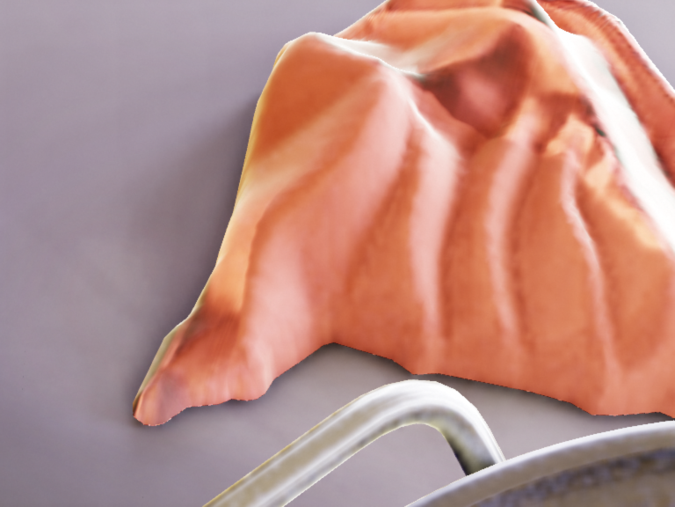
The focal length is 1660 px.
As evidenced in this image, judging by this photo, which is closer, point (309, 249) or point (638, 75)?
point (309, 249)

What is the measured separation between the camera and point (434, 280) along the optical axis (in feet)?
1.727

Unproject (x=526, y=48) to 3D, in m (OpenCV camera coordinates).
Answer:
(0.063, -0.069, 0.558)

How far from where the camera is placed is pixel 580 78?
1.814ft

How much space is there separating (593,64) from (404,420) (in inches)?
12.04

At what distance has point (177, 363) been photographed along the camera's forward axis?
1.684 ft

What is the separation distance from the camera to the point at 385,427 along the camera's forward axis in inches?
11.71

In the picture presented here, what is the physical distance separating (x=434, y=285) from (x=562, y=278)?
4.0cm

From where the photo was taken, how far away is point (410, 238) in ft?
1.719

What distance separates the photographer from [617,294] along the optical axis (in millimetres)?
519

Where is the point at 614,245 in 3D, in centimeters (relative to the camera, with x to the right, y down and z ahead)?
(8.8, -0.3, 52.4)

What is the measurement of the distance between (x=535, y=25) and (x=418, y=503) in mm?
293

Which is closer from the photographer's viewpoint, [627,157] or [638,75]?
[627,157]

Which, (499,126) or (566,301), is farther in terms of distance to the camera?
(499,126)

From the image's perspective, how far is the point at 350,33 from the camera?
0.600 meters

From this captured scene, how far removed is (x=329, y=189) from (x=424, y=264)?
38 millimetres

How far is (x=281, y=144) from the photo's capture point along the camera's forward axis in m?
0.557

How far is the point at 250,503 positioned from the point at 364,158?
10.19 inches

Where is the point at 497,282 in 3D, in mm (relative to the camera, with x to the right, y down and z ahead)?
(50, 9, 523)

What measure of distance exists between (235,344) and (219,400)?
2.0 centimetres

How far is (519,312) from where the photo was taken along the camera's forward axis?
1.724 feet
